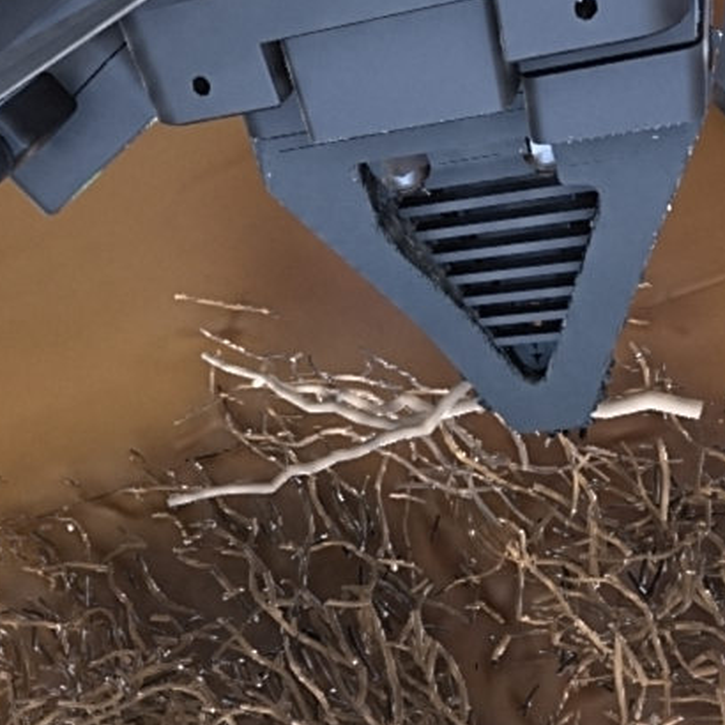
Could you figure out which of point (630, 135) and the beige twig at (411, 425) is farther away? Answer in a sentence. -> Seen from the camera, of point (630, 135) and the beige twig at (411, 425) the further one is the beige twig at (411, 425).
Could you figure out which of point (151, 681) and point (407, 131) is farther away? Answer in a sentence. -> Seen from the camera, of point (151, 681) and point (407, 131) the further one is point (151, 681).
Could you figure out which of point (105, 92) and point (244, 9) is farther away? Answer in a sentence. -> Seen from the camera, of point (105, 92) and point (244, 9) the further one is point (105, 92).
